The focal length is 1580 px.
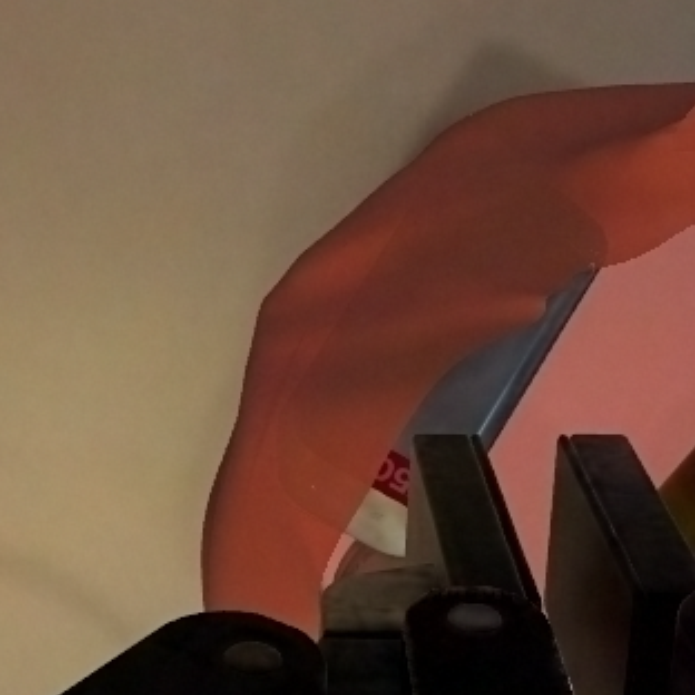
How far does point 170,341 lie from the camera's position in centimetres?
42.1

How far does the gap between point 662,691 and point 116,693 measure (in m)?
0.049

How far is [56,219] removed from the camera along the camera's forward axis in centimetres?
41.0

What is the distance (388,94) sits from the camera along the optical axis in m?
0.408

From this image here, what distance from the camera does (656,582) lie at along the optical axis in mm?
138

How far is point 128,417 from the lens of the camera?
16.78 inches

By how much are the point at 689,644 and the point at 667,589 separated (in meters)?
0.012

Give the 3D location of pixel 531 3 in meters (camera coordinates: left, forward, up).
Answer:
(-0.047, 0.405, 0.088)

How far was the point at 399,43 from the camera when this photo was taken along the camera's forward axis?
40.5 cm

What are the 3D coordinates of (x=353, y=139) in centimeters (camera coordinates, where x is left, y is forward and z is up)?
(-0.1, 41.1, 5.4)

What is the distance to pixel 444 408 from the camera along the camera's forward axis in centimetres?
36.7

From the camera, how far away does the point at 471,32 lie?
1.331ft

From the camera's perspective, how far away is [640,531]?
0.147 m

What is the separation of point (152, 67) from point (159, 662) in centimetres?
30.2

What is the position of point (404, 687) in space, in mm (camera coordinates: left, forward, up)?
(-4, 123, -26)
